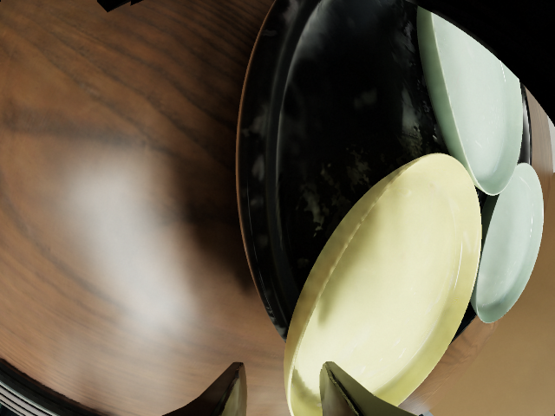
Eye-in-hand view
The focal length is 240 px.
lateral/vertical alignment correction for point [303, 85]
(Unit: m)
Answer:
Right by 0.008 m; up by 0.115 m.
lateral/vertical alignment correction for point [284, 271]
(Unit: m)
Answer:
Right by 0.001 m; up by 0.036 m.
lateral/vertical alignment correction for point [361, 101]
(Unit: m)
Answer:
Right by 0.038 m; up by 0.113 m.
